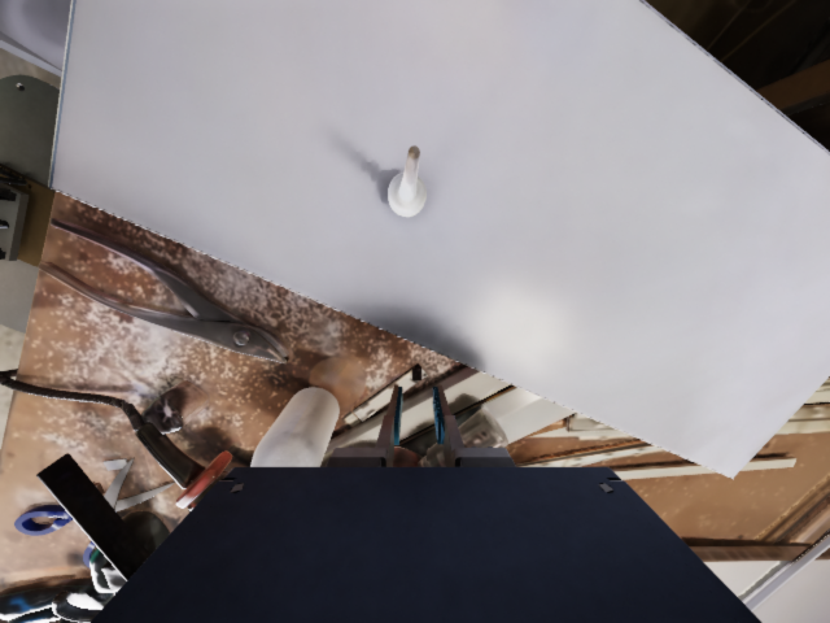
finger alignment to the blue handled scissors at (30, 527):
40.5 centimeters to the left / 16.6 centimeters down
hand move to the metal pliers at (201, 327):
18.9 centimeters to the left / 5.0 centimeters up / 2.4 centimeters forward
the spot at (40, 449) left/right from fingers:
37.2 centimeters to the left
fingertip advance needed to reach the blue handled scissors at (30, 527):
2.8 centimeters
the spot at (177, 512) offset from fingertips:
26.7 centimeters to the left / 16.6 centimeters down / 4.4 centimeters forward
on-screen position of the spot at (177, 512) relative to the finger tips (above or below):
below
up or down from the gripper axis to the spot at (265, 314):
up
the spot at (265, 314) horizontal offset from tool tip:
13.9 centimeters to the left
